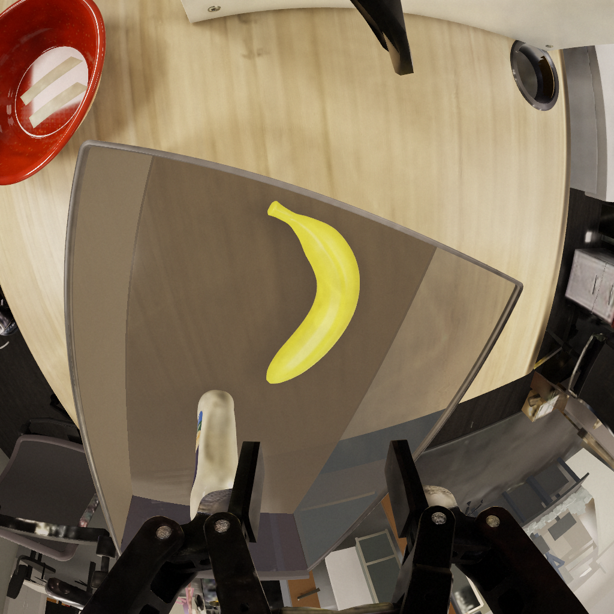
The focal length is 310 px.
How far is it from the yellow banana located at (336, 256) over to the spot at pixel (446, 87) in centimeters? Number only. 19.9
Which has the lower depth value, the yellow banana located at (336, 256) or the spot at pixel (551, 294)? yellow banana located at (336, 256)
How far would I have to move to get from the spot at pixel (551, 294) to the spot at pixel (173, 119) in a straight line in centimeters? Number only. 51.3
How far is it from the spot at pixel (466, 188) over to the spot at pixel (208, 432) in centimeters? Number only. 34.2
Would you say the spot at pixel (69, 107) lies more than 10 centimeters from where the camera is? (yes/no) yes
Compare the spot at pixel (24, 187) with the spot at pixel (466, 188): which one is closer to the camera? spot at pixel (24, 187)
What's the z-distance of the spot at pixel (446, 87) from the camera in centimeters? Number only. 22.0
